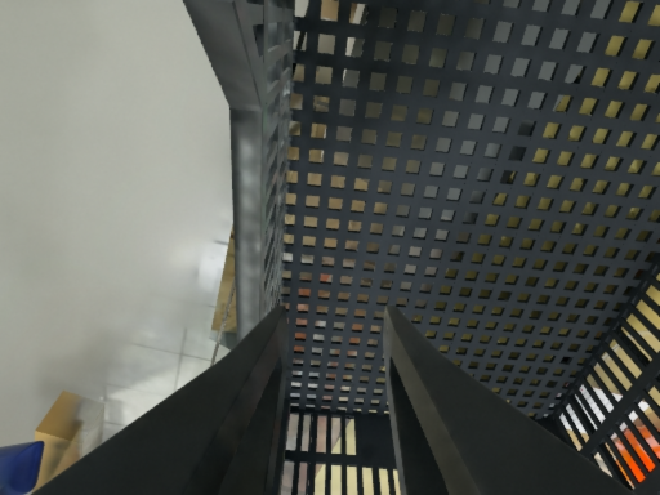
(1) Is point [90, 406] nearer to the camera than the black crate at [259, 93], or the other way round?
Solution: black crate at [259, 93]
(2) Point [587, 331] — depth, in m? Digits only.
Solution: 0.302
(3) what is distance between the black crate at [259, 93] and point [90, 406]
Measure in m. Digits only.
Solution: 1.969
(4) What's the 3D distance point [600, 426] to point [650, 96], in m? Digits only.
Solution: 0.243
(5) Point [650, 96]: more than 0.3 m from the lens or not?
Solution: no
